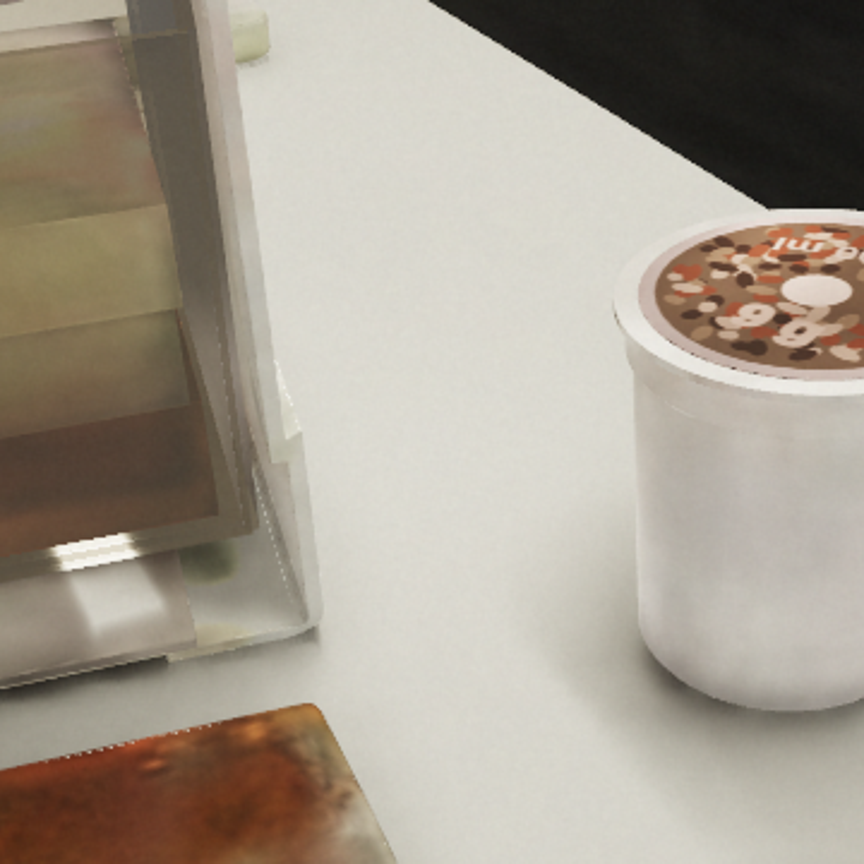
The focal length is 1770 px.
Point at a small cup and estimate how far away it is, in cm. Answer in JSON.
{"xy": [817, 349], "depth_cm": 19.0}
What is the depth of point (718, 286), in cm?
20.3
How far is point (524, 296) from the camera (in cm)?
30.7
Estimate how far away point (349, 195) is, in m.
0.35
